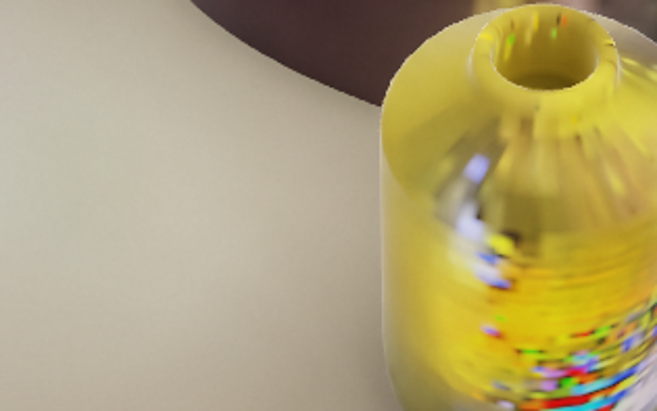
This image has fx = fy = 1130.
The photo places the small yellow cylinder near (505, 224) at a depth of 20.2 centimetres.
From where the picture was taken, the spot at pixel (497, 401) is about 24.3 centimetres away.
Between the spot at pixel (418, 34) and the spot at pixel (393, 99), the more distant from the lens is the spot at pixel (418, 34).
